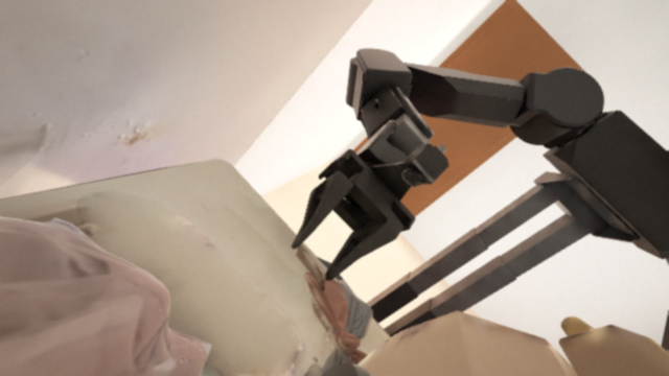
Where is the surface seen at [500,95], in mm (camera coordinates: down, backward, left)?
(-175, -556, -313)

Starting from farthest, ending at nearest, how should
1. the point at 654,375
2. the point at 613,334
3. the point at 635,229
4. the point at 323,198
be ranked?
the point at 635,229
the point at 323,198
the point at 613,334
the point at 654,375

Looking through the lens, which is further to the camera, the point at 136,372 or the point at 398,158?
the point at 398,158

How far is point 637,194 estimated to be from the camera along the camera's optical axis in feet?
1.690

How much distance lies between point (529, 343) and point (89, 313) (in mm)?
212

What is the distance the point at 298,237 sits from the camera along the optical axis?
272 mm

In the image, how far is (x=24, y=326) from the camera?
105 millimetres

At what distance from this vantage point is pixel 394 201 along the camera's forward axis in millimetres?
296

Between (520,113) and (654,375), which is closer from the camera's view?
(654,375)

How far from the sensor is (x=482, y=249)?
734mm

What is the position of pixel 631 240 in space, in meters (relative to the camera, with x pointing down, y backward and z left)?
(0.097, -0.542, -0.548)

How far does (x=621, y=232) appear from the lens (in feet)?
1.922

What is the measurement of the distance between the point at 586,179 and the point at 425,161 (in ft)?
1.629

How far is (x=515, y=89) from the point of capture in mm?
556

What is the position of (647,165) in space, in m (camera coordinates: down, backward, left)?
(-0.039, -0.507, -0.539)

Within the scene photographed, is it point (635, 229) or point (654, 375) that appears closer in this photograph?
point (654, 375)

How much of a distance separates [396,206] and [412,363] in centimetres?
15.7

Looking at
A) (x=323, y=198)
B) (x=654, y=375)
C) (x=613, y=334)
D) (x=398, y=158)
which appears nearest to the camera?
(x=654, y=375)

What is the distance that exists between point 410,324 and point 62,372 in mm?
837

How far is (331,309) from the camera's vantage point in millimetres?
299

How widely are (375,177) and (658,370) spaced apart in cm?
21.4

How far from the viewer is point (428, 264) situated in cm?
81.4

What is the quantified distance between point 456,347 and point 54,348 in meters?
0.176
